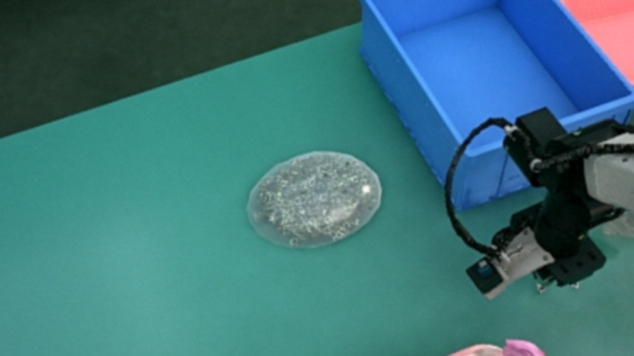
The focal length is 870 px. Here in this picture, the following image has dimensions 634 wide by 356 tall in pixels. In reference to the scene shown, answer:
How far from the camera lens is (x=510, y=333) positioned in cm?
107.1

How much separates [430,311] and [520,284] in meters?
0.123

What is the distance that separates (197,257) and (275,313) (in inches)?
5.33

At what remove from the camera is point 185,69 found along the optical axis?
7.551ft

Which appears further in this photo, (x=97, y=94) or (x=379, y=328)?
(x=97, y=94)

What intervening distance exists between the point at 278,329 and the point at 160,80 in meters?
1.331

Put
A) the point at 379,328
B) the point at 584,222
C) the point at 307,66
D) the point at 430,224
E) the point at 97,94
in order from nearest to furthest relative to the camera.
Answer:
the point at 584,222, the point at 379,328, the point at 430,224, the point at 307,66, the point at 97,94

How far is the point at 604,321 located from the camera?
1079mm

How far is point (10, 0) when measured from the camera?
2.473 metres

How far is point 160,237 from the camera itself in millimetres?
1162

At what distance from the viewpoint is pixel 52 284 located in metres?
1.122

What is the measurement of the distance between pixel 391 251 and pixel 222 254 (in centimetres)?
22.2

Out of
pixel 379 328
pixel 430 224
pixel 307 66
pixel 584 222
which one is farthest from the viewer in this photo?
pixel 307 66

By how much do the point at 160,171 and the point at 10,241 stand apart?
223mm

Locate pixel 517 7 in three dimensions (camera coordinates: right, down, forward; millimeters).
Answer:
(308, -261, 1337)

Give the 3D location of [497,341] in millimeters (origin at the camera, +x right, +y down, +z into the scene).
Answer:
(221, 199, 1066)

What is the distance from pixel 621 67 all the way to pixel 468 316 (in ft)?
1.615

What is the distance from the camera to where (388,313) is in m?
1.089

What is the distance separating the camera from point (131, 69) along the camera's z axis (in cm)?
230.5

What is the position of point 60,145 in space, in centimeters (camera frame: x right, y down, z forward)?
(-37.4, -4.7, 125.8)

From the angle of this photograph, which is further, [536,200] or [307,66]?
[307,66]

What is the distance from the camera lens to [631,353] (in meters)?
1.053
